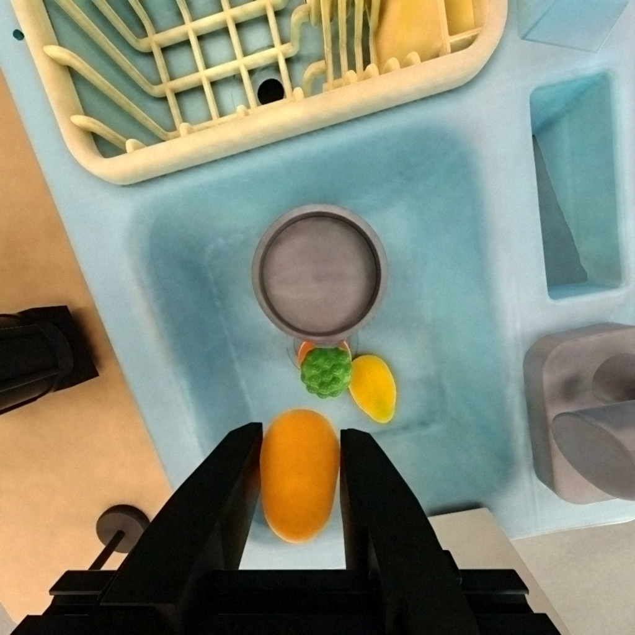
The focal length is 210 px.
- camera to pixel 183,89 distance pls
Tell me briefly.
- About 5 inches from the camera.
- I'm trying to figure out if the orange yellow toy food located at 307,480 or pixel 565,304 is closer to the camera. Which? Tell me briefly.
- It looks like the orange yellow toy food located at 307,480 is nearer.
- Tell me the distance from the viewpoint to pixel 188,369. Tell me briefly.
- Estimated at 5 inches.
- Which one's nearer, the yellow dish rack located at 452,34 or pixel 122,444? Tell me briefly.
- Pretty sure it's the yellow dish rack located at 452,34.
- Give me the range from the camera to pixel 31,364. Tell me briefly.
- 7 inches or so.
